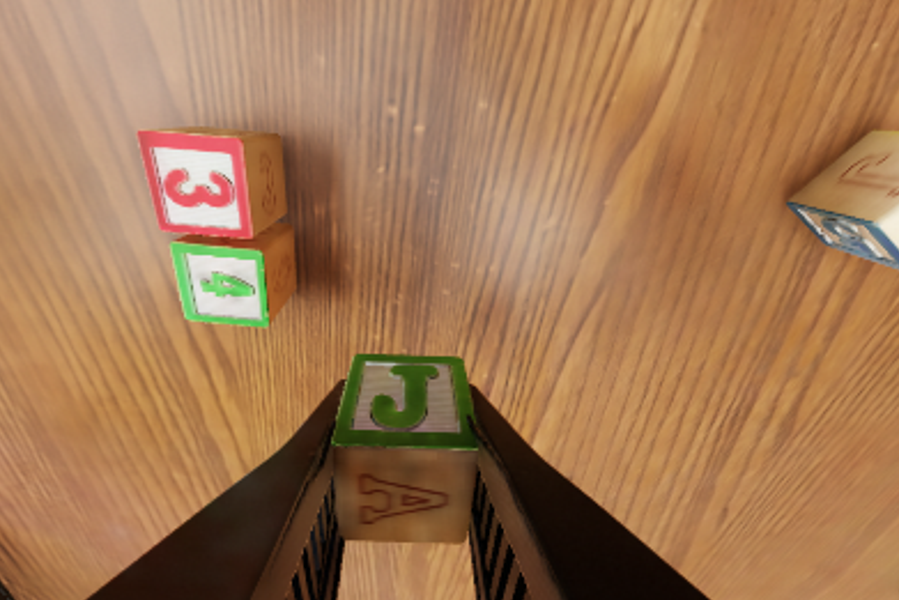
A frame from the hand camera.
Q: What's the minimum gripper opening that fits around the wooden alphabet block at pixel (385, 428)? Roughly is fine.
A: 3 cm
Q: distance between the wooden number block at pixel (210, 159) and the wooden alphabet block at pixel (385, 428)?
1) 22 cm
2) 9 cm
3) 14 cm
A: 2) 9 cm
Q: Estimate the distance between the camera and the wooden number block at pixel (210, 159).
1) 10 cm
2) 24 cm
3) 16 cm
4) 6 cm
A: 1) 10 cm
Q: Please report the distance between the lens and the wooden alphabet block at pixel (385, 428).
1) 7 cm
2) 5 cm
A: 1) 7 cm
